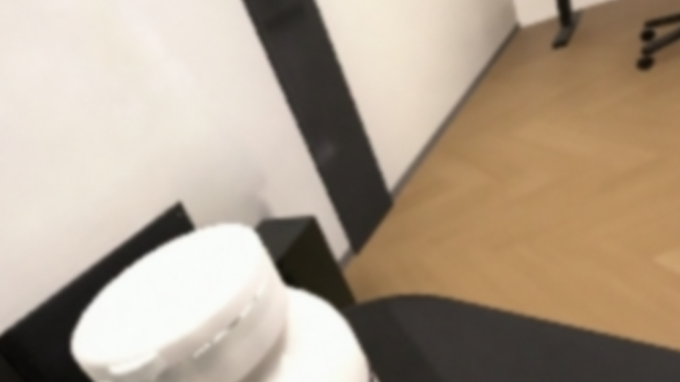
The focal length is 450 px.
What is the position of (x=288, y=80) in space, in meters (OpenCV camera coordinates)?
(-0.192, -0.343, 1.417)

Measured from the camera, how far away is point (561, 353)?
161 mm

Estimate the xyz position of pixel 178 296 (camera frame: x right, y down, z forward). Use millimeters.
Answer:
(-29, 18, 73)

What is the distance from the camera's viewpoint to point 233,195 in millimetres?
1211

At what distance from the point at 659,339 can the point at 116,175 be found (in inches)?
46.18

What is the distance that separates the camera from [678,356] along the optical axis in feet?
0.486

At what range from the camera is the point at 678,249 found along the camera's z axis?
47.24 inches

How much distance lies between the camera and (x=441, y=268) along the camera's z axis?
1.428 meters

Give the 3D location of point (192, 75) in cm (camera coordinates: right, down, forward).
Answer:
(-40.3, -29.9, 113.1)

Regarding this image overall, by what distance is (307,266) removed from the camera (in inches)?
39.85

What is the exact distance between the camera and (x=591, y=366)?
0.153 meters

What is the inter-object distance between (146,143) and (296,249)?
1.420 ft

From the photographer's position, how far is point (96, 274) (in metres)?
0.796

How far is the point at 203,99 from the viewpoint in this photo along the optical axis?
1153 mm
